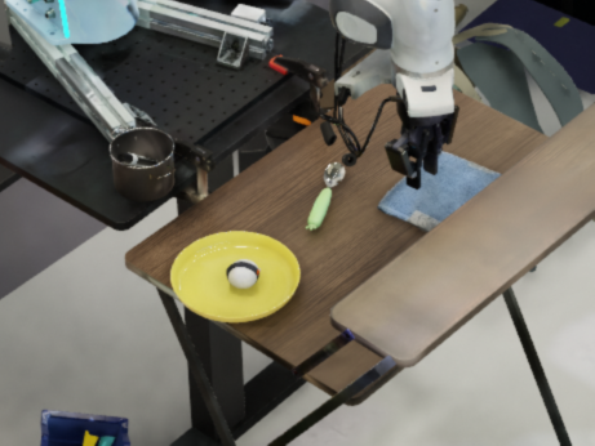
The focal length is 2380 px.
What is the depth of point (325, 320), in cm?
332.3
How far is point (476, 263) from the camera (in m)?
3.21
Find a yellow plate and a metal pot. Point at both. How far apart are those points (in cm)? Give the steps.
Yellow plate: pixel (187, 273), depth ≈ 340.9 cm
Metal pot: pixel (158, 184), depth ≈ 348.6 cm
Offset across the image ≈ 13.0 cm
Depth offset = 348.6 − 340.9 = 7.7 cm
Straight-line distance = √(offset across the image² + depth offset²) = √(13.0² + 7.7²) = 15.1 cm
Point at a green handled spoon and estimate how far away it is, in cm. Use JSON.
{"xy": [319, 213], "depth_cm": 348.4}
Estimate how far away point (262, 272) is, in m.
3.40
